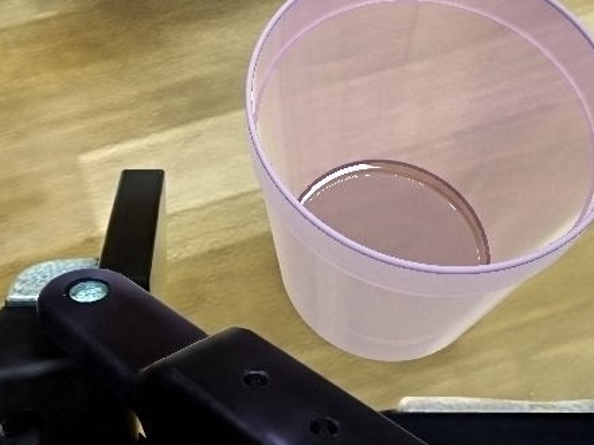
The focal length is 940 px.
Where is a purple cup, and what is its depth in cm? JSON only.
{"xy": [397, 172], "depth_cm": 26.1}
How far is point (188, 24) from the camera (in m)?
0.301
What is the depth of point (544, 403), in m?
0.097
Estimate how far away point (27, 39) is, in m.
0.299
